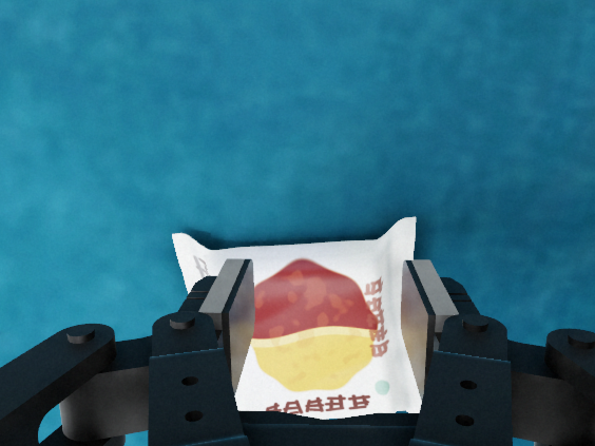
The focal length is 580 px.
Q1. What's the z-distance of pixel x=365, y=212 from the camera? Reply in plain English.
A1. That's 23.8cm.

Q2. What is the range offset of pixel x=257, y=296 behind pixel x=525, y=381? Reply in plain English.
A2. It's 11.8cm farther away.

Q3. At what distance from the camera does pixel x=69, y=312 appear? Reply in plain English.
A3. It's roughly 25.9cm from the lens.

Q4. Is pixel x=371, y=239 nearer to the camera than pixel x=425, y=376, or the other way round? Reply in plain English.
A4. Pixel x=425, y=376, it seems.

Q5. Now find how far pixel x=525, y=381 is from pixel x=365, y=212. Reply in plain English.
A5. Just about 13.5cm.

